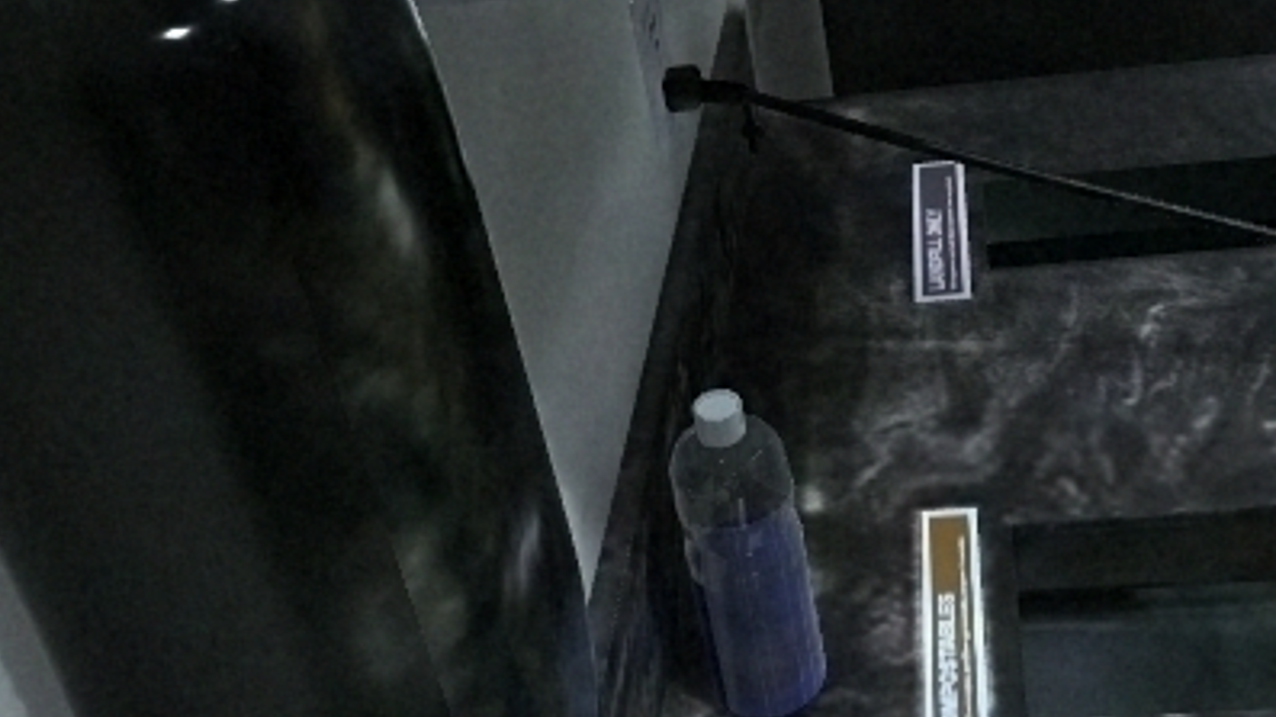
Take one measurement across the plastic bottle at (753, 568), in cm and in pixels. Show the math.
True span ≈ 5.7 cm
Opposite edges: (691, 581), (806, 558)
Span in pixels = sqrt((806 - 691)^2 + (581 - 558)^2) = 117 px
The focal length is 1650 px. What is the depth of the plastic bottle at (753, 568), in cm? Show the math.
Distance from the camera = focal length * true span / span in pixels = 1650 * 5.7 / 117 = 80.4 cm
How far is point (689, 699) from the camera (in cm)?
86.3
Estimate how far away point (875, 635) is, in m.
0.89
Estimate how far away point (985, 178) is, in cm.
129.2
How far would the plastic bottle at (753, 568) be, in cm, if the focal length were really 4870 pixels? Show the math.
Distance from the camera = focal length * true span / span in pixels = 4870 * 5.7 / 117 = 237.3 cm
